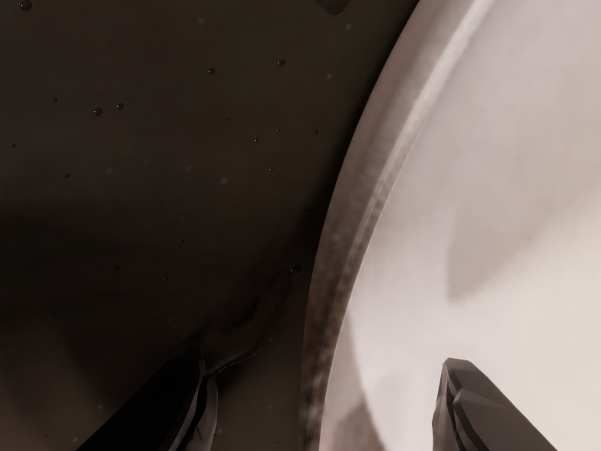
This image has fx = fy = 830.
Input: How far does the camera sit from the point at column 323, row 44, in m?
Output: 0.087m
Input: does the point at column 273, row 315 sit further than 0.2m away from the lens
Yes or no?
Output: no
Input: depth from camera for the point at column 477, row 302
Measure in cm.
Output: 11.6cm
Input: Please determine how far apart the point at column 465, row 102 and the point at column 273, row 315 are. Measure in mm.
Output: 35mm
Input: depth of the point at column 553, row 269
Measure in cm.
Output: 11.9cm
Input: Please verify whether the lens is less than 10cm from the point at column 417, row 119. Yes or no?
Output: yes
